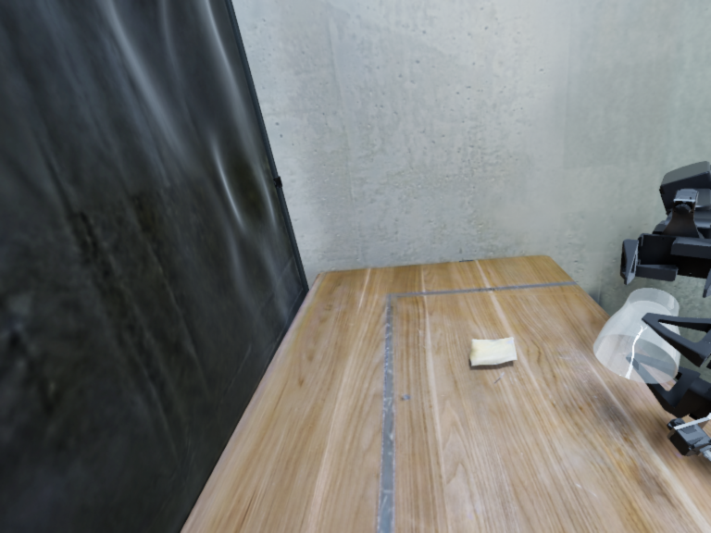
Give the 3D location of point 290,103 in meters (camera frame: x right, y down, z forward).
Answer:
(-0.194, -0.485, 1.154)

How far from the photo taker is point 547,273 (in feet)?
3.56

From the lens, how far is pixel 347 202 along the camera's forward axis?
1237 mm

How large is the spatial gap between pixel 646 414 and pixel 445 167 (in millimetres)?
793

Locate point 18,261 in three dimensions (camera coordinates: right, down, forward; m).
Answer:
(-0.274, -0.004, 0.317)

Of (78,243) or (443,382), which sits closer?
(78,243)

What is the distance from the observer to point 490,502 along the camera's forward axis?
1.598 ft

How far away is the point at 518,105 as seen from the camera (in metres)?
1.08

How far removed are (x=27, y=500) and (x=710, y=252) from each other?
0.84m

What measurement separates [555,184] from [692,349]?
32.04 inches

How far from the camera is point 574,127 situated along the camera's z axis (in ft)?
3.54

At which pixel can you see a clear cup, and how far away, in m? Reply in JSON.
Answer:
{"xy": [635, 349], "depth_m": 0.542}

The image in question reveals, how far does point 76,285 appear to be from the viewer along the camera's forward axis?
36.8 cm

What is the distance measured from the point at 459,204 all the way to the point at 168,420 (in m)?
0.98

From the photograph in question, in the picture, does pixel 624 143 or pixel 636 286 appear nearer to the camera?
pixel 624 143

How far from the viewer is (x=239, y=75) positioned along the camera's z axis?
98.1 centimetres

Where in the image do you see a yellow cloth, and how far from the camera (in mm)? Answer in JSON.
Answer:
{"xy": [505, 350], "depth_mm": 742}

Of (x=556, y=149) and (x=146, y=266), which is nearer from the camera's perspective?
(x=146, y=266)

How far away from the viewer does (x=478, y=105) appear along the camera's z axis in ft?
3.58
